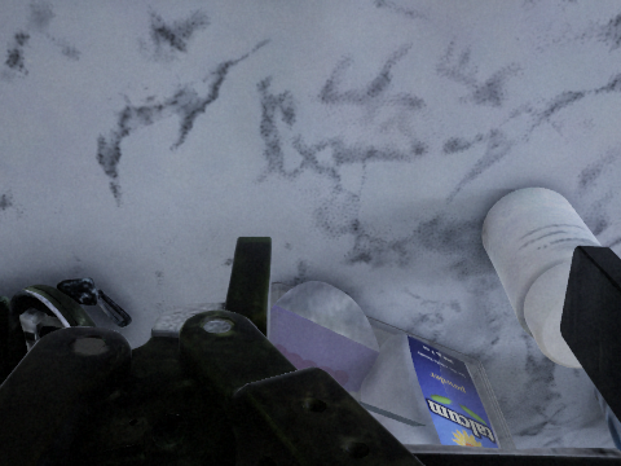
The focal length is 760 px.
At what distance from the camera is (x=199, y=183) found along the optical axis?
0.41 m

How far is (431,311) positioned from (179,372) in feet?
1.16

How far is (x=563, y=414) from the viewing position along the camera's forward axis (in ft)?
1.63

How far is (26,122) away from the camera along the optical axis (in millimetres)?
391

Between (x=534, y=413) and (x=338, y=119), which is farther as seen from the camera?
(x=534, y=413)

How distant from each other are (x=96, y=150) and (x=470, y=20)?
0.661 ft

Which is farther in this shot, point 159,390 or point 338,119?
point 338,119

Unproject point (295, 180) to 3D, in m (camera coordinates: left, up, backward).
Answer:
(0.008, 0.028, -0.412)

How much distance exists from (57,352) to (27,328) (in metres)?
0.34

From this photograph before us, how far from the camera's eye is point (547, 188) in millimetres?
420

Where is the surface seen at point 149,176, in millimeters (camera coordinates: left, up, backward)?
(86, 30, -408)

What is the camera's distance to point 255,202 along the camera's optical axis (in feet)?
1.37

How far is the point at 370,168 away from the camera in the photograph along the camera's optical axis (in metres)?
0.41

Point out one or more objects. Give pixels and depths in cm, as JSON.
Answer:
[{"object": "white pill bottle", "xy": [523, 228], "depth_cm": 38.5}]

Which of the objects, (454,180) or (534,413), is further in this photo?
(534,413)

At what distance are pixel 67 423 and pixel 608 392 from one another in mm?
99

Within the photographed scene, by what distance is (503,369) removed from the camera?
1.569ft

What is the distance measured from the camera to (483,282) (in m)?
0.45
